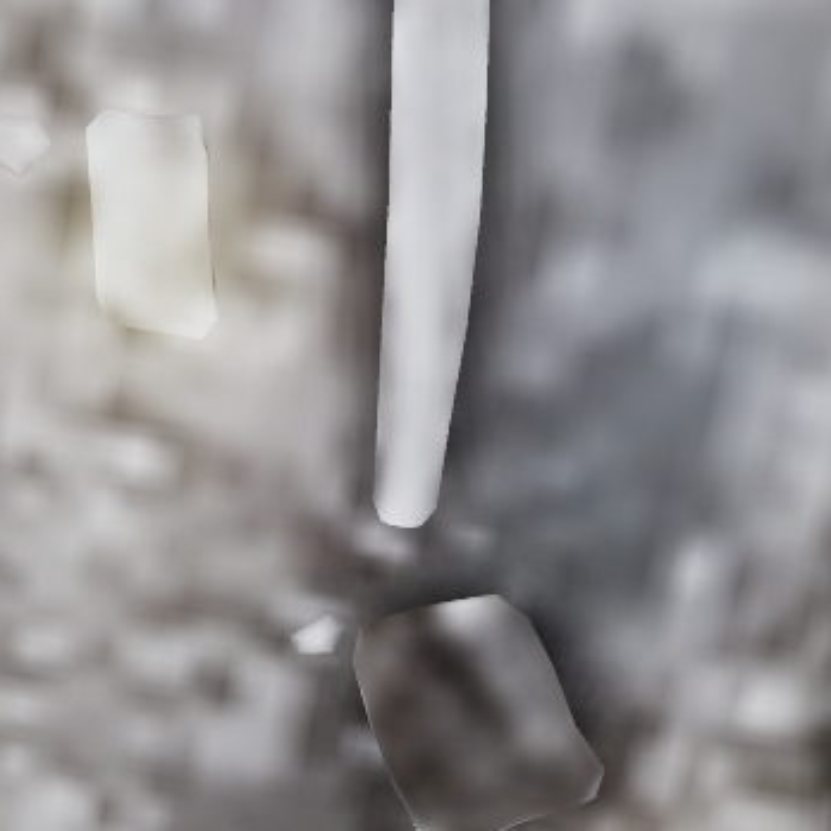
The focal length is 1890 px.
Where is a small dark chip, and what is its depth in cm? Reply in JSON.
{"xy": [466, 739], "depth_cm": 13.2}
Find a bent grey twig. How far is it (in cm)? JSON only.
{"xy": [431, 290], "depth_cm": 12.7}
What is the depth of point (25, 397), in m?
0.134
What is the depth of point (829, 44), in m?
0.128
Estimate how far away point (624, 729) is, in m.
0.142
